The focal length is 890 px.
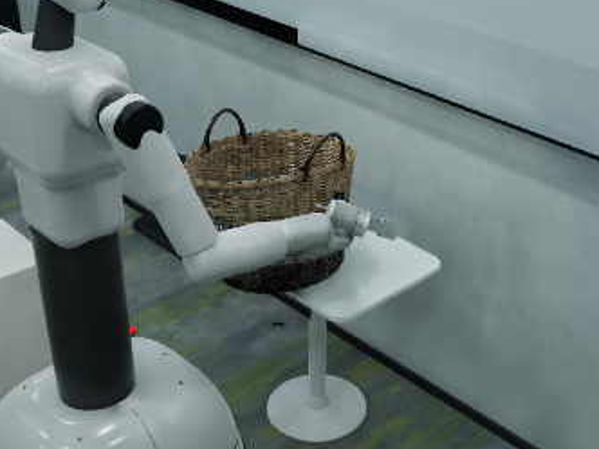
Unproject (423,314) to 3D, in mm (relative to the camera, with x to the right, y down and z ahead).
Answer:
(372, 272, 2651)

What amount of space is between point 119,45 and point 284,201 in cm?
162.2

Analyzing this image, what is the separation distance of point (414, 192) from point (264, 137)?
46.2cm

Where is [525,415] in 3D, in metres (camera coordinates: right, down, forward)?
(0.642, 0.544, 2.466)

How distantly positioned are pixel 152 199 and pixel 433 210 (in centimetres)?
106.2

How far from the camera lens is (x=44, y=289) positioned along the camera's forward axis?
1891 mm

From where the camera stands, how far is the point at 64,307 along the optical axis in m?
1.884

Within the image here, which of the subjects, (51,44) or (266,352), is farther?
(266,352)

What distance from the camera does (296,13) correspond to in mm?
2588

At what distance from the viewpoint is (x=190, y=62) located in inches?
122.62

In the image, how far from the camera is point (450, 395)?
2.676m

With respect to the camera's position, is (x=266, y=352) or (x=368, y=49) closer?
(x=368, y=49)

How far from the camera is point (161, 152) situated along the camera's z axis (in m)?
1.585

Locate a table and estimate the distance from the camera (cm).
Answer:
(379, 278), 226.8 cm

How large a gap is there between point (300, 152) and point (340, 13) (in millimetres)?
411

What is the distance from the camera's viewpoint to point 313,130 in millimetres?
2745

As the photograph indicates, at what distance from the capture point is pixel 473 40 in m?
2.135
